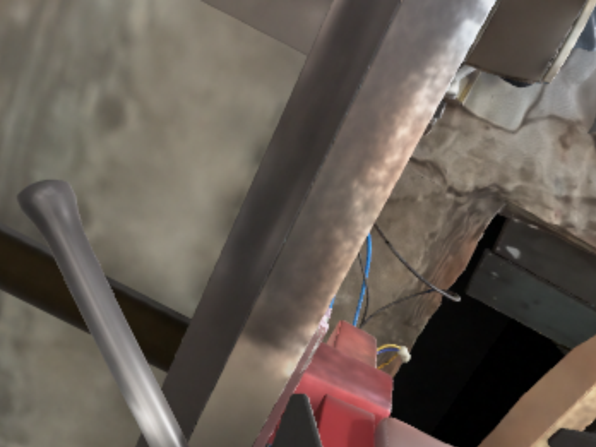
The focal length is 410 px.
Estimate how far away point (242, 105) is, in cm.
51.2
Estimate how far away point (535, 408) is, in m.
0.295
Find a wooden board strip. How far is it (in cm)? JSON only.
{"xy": [555, 396], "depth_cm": 28.1}
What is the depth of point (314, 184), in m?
0.197
